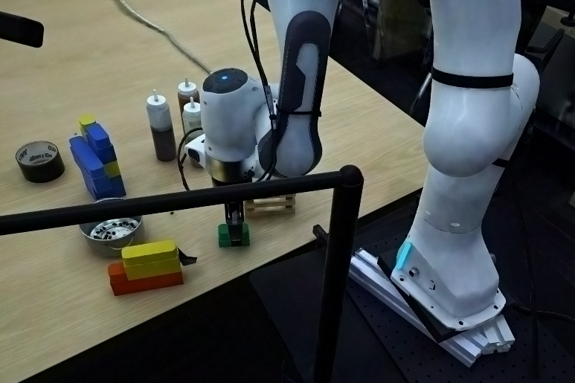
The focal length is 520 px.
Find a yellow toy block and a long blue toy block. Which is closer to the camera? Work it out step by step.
Yellow toy block: pixel (135, 256), depth ≈ 92.1 cm
Long blue toy block: pixel (95, 175), depth ≈ 104.3 cm
Depths: 92.1 < 104.3
Closer to the camera: yellow toy block
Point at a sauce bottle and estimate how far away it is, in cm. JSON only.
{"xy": [163, 146], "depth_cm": 120.7}
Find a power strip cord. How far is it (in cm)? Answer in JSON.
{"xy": [190, 55], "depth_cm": 155.4}
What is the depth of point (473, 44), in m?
0.644
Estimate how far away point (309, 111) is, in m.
0.771
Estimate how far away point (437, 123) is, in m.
0.673
